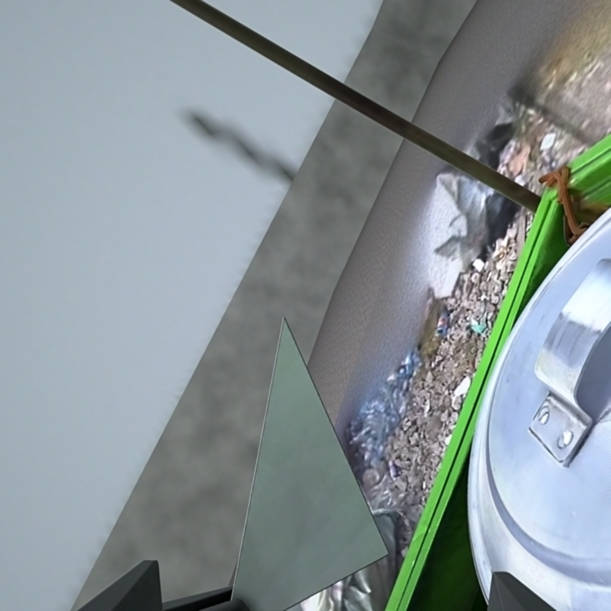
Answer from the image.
For the TCP to aim directly at the orange-brown string, the required in-plane correction is 19.6 cm to the right and 5.9 cm up.
The side-to-side move that centers the gripper on the surface at [487, 600] is 8.3 cm to the right.
Per the wrist feed, pointing the jaws at the surface at [596, 293] needs a move up.
